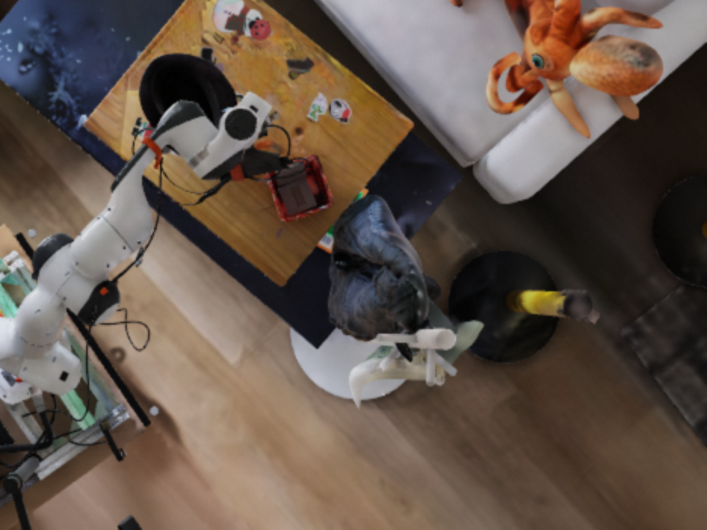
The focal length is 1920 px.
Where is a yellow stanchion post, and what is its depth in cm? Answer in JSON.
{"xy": [512, 281], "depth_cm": 542.8}
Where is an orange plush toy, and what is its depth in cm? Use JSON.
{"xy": [567, 35], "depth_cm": 489.9}
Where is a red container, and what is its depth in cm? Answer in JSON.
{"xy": [321, 191], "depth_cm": 454.6}
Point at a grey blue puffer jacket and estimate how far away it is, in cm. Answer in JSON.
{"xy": [392, 287], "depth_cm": 414.2}
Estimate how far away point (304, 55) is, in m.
4.569
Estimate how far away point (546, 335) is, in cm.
543.5
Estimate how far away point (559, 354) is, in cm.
546.5
